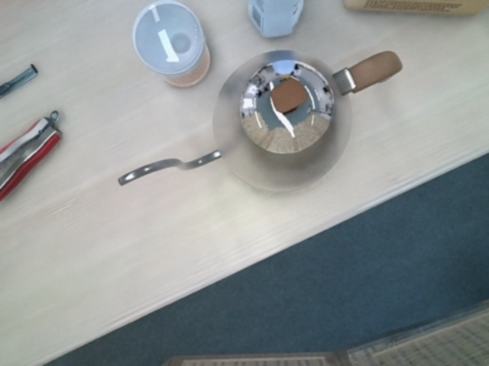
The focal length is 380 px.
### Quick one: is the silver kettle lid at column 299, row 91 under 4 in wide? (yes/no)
yes

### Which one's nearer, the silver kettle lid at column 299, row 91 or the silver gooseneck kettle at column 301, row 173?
silver kettle lid

